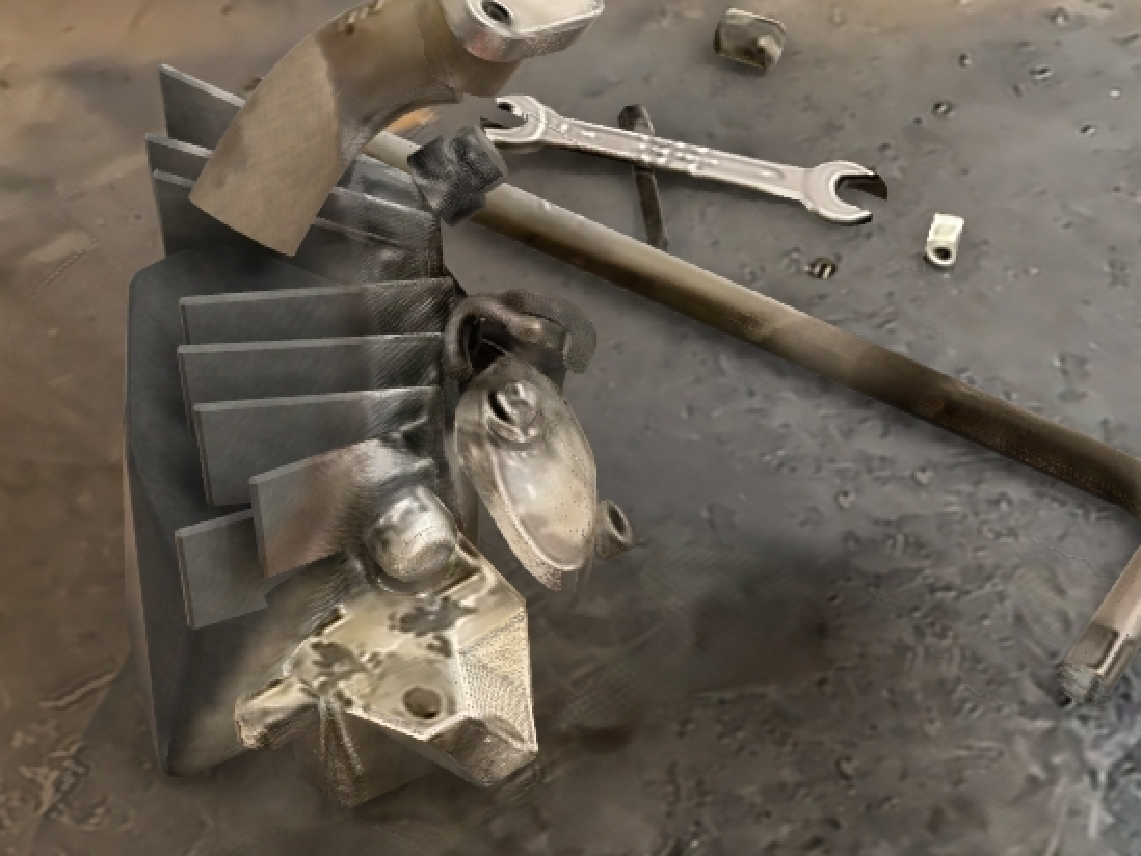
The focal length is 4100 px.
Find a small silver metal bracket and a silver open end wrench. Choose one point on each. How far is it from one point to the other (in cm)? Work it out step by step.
Small silver metal bracket: pixel (940, 258), depth: about 108.4 cm
Silver open end wrench: pixel (595, 142), depth: about 111.0 cm
Offset across the image: about 9.7 cm
Depth offset = 111.0 - 108.4 = 2.6 cm
Straight-line distance = sqrt(offset across the image^2 + depth offset^2) = sqrt(9.7^2 + 2.6^2) = 10.0 cm
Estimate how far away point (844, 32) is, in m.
1.155
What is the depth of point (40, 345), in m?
1.071
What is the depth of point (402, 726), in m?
0.920
